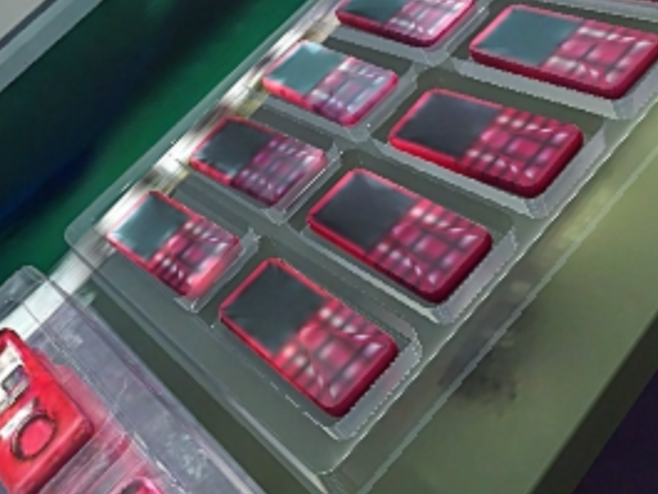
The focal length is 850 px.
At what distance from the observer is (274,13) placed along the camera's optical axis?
0.776 metres

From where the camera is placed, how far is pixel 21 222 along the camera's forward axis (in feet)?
2.391

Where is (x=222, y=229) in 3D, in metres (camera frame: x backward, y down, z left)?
(-0.554, -0.012, 0.071)

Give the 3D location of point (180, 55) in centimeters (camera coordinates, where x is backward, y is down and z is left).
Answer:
(-79.9, -18.6, 14.5)

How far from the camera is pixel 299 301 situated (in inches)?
19.28

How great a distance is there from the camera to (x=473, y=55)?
0.568 metres

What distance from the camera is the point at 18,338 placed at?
482mm

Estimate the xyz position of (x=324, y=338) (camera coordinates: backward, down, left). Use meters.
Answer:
(-0.466, 0.048, 0.004)

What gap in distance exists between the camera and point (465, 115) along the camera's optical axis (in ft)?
1.741

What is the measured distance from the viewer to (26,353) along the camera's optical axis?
0.468 m

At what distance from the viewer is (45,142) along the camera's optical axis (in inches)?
31.51

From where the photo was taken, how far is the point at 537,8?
0.567m
